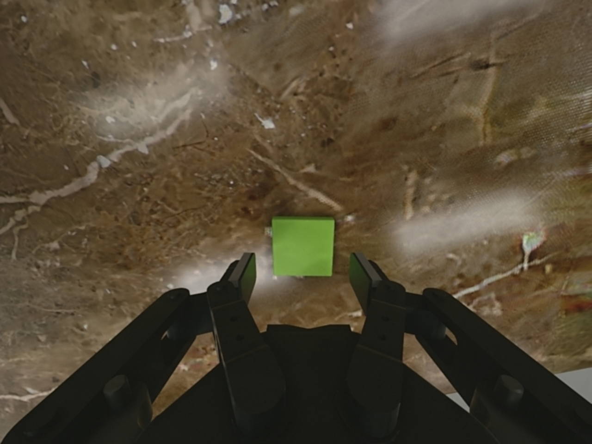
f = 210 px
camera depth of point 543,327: 20.0 cm
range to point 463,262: 18.2 cm
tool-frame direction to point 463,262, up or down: down
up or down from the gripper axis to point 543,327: down
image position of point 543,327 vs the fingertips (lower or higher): lower
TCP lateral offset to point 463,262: right: 13.8 cm
